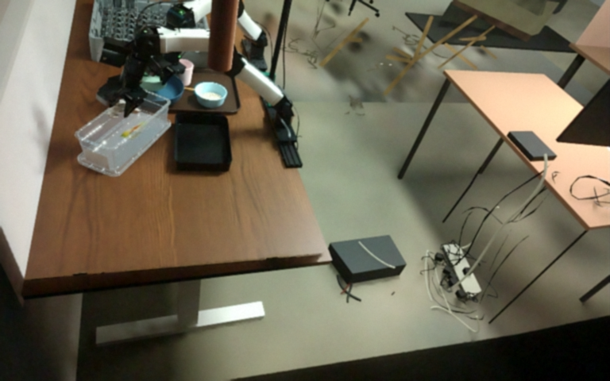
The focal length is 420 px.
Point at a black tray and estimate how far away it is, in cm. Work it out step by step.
Location: (209, 152)
Edge pixels: (174, 141), (230, 143)
Span in the image = √((230 − 174)² + (143 − 141)²) = 56 px
Actual span ≈ 18.7 cm
Depth = focal length × actual span / span in the image = 420 × 18.7 / 56 = 140.2 cm
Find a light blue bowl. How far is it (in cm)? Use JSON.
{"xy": [220, 89], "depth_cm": 168.1}
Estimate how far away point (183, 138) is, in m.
1.482
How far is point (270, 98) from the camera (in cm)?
146.1
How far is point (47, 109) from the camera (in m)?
1.333
